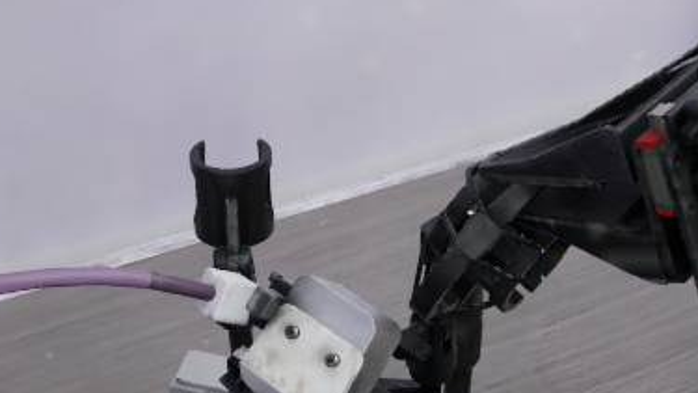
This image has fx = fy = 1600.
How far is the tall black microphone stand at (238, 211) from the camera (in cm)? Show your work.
Actual size ≈ 4.0 cm
Endpoints: (193, 214), (273, 210)
Size in the image = √((273 - 193)² + (214 - 210)²) = 80 px
Depth = focal length × actual size / size in the image = 1600 × 4.0 / 80 = 80.0 cm
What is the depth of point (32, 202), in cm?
118.6
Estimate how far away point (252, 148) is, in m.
1.261
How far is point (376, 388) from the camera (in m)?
0.659
